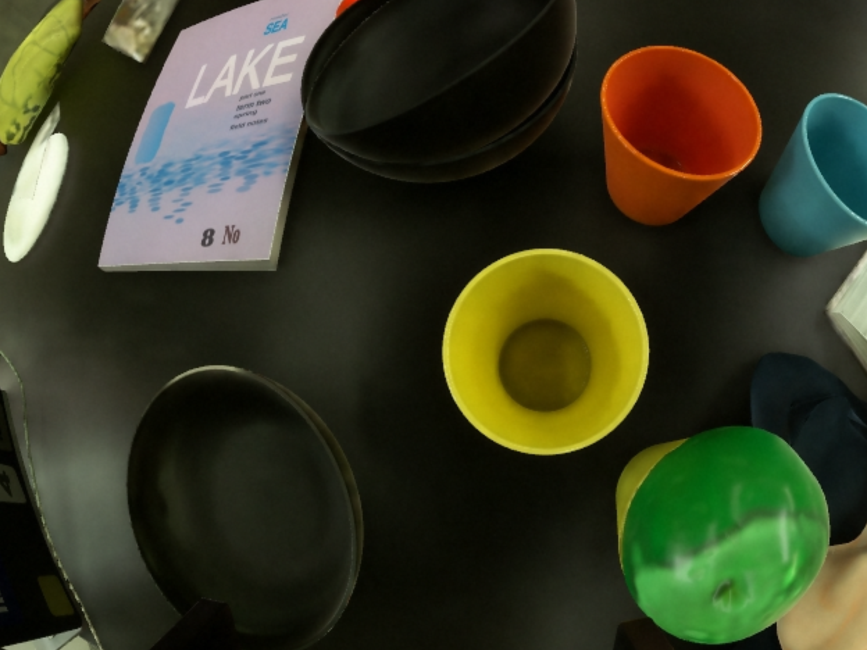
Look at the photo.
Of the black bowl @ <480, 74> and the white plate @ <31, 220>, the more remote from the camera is the white plate.
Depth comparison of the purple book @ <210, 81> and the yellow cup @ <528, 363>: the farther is the purple book.
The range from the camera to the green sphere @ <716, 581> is 4.0 in.
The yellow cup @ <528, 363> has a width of 3.1 in.
